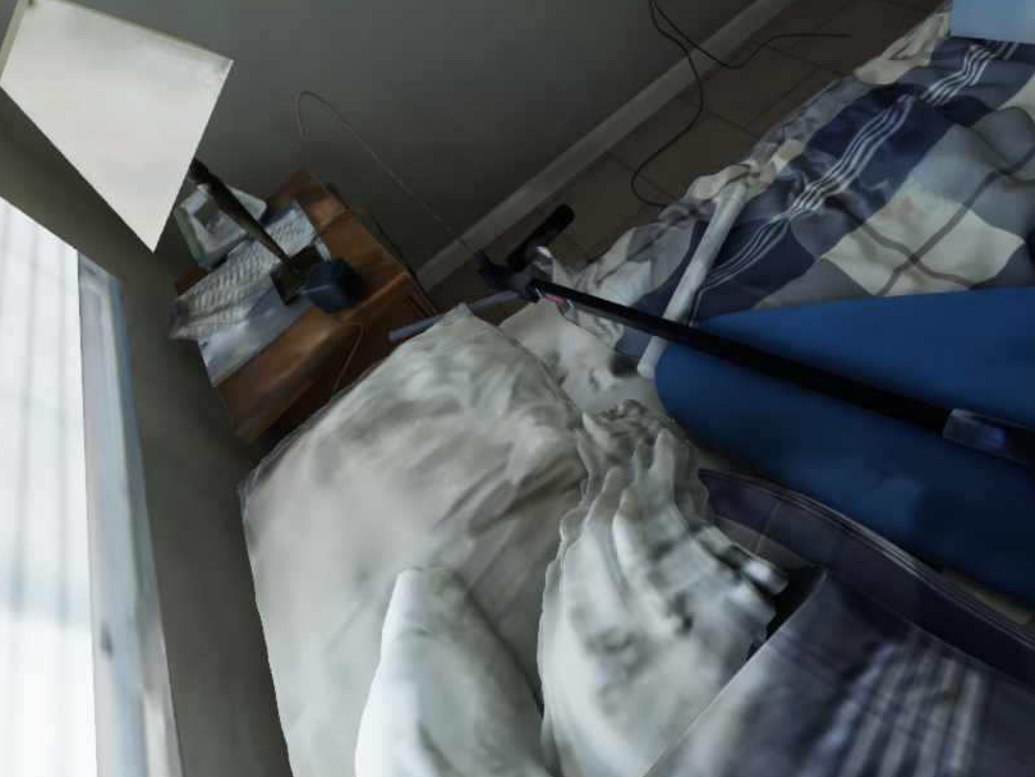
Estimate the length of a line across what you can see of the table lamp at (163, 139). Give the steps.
Actual size ≈ 23.1 cm
Opposite edges: (102, 196), (223, 85)
Size in the image = √((223 − 102)² + (196 − 85)²) = 164 px
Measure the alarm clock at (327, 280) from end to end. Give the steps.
Actual size ≈ 10.3 cm
Opposite edges: (313, 265), (353, 306)
Size in the image = √((353 − 313)² + (306 − 265)²) = 57 px
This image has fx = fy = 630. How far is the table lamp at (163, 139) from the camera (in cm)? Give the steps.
Depth = focal length × actual size / size in the image = 630 × 23.1 / 164 = 88.7 cm
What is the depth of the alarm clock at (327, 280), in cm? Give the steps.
Depth = focal length × actual size / size in the image = 630 × 10.3 / 57 = 113.8 cm
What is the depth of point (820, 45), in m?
1.963
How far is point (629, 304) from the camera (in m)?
0.828
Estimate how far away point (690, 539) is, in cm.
40.8
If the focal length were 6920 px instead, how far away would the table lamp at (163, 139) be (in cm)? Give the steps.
Depth = focal length × actual size / size in the image = 6920 × 23.1 / 164 = 974.7 cm
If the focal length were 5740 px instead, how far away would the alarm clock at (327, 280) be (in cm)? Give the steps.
Depth = focal length × actual size / size in the image = 5740 × 10.3 / 57 = 1037.2 cm
